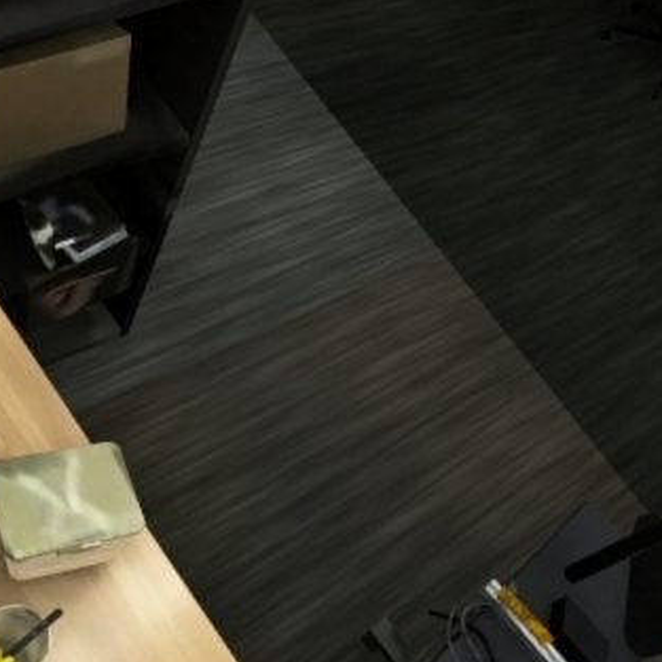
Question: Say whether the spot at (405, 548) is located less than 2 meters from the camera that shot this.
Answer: no

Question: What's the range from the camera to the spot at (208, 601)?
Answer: approximately 2.25 meters

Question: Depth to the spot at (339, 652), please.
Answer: approximately 2.31 meters

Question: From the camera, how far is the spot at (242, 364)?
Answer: approximately 2.67 meters

